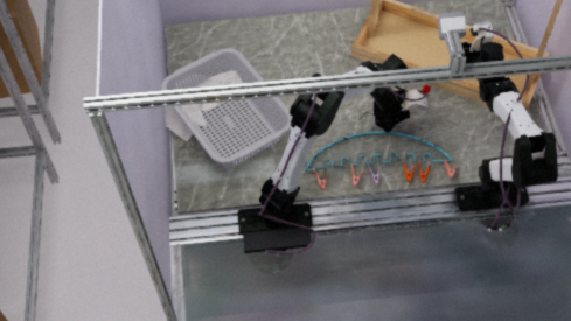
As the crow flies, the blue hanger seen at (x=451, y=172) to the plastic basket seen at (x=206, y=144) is 0.70 m.
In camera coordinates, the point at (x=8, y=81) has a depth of 2.90 m.
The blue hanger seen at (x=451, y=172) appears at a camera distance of 2.35 m.
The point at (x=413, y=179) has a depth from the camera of 2.36 m.
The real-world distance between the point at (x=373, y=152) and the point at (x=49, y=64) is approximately 1.69 m.
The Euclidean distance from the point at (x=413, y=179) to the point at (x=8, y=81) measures 1.47 m.
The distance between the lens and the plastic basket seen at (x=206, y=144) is 2.31 m.
